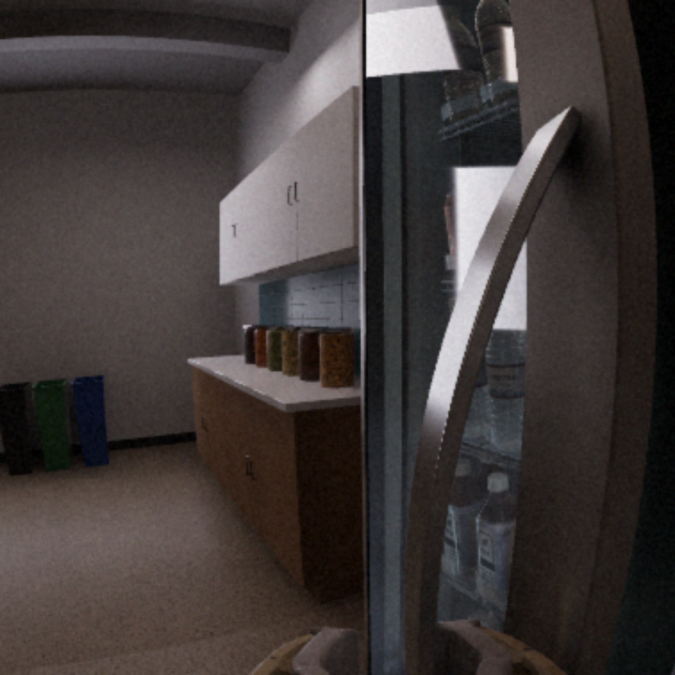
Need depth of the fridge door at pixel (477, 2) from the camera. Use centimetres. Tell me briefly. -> Roughly 21.0 centimetres.
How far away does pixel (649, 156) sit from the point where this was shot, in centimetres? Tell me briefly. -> Roughly 10.8 centimetres from the viewpoint.
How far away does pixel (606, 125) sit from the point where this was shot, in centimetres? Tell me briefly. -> I'd estimate 11.0 centimetres.
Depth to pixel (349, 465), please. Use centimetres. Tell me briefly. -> The camera is 199.4 centimetres from pixel (349, 465).
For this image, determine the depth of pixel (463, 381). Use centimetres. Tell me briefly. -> Roughly 12.3 centimetres from the viewpoint.
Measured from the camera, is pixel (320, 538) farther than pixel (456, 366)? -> yes
